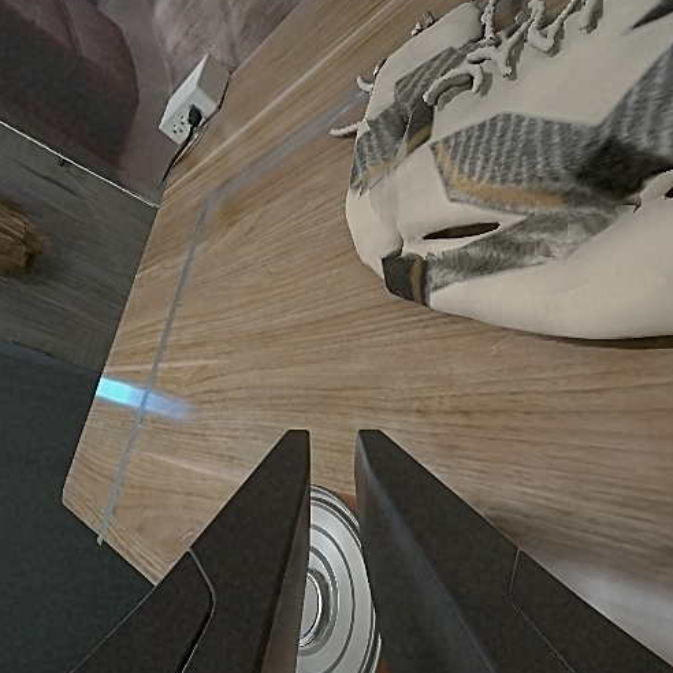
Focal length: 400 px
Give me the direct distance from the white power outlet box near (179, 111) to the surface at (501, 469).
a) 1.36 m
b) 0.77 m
b
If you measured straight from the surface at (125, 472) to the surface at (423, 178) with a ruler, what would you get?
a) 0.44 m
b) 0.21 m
a
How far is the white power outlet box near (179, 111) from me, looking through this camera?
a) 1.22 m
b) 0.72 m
b
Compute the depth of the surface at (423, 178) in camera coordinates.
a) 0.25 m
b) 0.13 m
a
